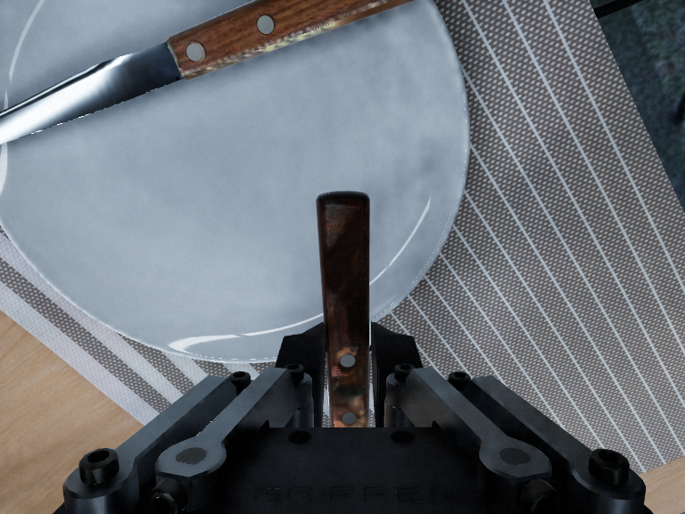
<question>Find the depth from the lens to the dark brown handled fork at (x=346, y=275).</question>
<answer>The depth is 17.0 cm.</answer>
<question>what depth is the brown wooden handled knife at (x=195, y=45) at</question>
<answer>17.1 cm from the camera.</answer>
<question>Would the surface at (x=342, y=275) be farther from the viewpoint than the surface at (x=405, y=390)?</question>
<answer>yes</answer>
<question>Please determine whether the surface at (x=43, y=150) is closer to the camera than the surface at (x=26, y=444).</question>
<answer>yes</answer>
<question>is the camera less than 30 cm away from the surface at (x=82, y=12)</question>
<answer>yes</answer>
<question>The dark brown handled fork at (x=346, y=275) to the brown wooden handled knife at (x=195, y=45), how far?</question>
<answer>They're about 9.6 cm apart.</answer>
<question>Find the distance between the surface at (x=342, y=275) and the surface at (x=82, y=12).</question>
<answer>roughly 14.0 cm</answer>
